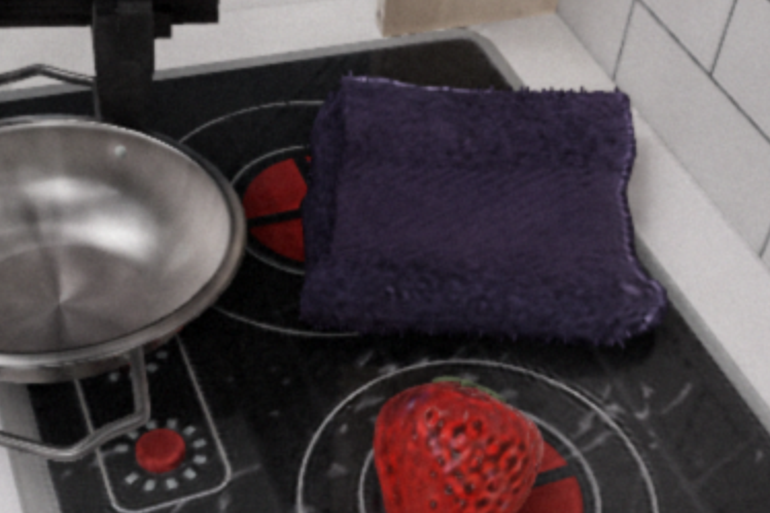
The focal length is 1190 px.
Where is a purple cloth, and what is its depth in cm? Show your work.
Pixel: (561, 268)
Opposite edges: (303, 200), (631, 219)
Size in the image = √((631 - 303)² + (219 - 200)²) = 329 px
Physical size ≈ 9.9 cm
Depth = focal length · physical size / size in the image = 1190 · 9.9 / 329 = 35.8 cm
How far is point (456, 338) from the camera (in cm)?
33.8
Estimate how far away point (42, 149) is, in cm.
33.6
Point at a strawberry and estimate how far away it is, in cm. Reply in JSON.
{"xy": [445, 487], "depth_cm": 26.7}
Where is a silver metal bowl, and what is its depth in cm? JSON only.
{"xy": [27, 227], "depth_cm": 33.7}
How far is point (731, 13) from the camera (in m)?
0.373
